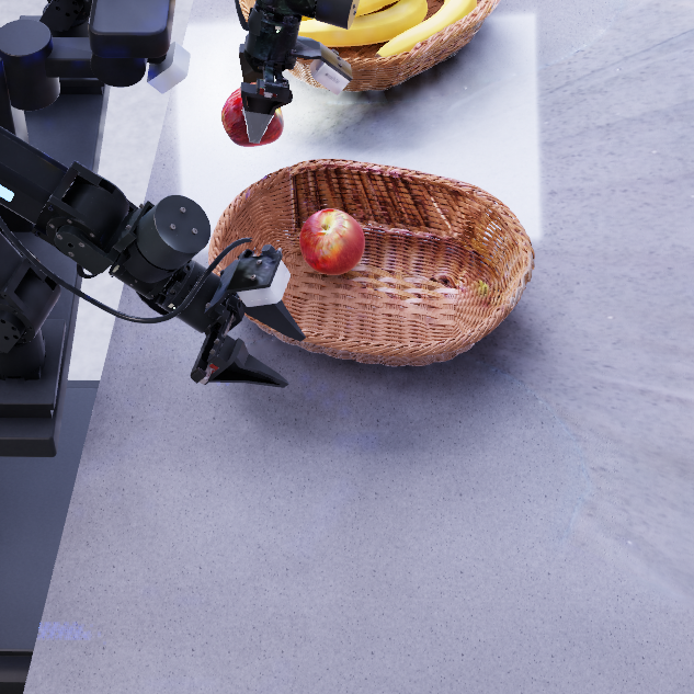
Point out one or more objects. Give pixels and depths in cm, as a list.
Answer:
- red apple (325, 232): 233.8 cm

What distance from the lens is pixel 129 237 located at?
1920 millimetres

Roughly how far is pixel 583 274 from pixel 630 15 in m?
0.477

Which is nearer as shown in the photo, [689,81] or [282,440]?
[282,440]

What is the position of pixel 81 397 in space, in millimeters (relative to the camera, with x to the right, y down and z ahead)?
(-391, 74, 2969)

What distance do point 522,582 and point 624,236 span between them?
0.519m

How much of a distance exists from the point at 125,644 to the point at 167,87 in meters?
0.600

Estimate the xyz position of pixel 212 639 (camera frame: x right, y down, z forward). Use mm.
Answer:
(-138, 300, 2066)

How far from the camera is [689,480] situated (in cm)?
218.9

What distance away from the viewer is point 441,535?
2.146 m

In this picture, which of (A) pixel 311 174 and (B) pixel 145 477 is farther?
(A) pixel 311 174

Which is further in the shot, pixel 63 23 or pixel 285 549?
pixel 63 23

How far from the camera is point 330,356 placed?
2.310m

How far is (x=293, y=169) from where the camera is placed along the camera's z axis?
2.406m

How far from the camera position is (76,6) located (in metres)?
2.407

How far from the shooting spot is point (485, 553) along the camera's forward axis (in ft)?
6.991

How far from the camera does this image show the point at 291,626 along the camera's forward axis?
2075 mm

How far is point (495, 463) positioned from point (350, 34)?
690 mm
